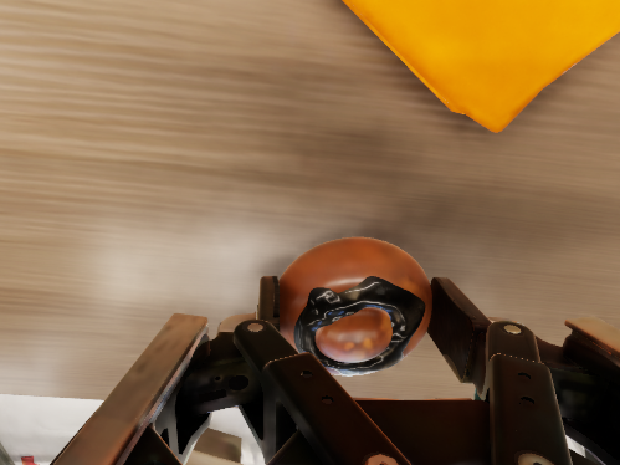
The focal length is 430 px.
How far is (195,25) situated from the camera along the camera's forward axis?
0.14 meters

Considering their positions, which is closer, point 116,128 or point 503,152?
point 116,128

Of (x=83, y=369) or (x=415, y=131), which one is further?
(x=83, y=369)

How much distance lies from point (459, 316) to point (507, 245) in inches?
2.93

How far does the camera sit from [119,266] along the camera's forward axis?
0.19m

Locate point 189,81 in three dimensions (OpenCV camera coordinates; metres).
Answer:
(-0.043, -0.052, 0.150)

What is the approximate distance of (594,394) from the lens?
0.12 metres

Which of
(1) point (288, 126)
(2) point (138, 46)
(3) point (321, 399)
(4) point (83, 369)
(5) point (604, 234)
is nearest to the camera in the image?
(3) point (321, 399)

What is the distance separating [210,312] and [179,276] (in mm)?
27

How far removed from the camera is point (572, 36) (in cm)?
13.9

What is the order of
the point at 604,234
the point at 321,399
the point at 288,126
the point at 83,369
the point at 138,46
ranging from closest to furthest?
the point at 321,399, the point at 138,46, the point at 288,126, the point at 604,234, the point at 83,369

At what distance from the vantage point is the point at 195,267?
0.20 meters

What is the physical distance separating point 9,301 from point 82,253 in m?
0.05

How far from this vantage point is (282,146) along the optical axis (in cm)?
16.7

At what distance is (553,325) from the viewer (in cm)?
23.5

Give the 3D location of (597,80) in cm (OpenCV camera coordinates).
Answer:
(9.9, -5.3, 16.4)

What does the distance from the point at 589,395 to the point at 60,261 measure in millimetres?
202

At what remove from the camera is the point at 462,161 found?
177mm

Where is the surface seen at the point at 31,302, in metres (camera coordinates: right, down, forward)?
(-0.137, 0.034, 0.199)

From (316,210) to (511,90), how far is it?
0.08 meters

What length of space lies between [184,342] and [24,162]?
11.2 centimetres

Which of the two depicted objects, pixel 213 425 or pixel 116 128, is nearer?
pixel 116 128

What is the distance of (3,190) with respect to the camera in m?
0.17
